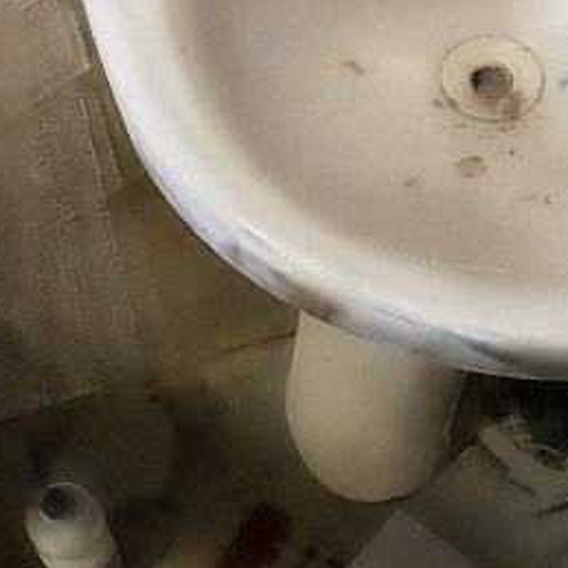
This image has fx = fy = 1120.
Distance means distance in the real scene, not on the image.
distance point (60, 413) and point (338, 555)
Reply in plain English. It's about 1.2 feet.
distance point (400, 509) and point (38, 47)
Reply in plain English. It's about 2.4 feet.
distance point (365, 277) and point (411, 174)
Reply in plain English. It's about 0.6 feet.
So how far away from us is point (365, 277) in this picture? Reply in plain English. Roughly 1.6 feet from the viewpoint.
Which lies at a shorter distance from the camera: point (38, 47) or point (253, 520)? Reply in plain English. Point (38, 47) is nearer the lens.
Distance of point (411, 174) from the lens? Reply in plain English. The depth is 2.2 feet.
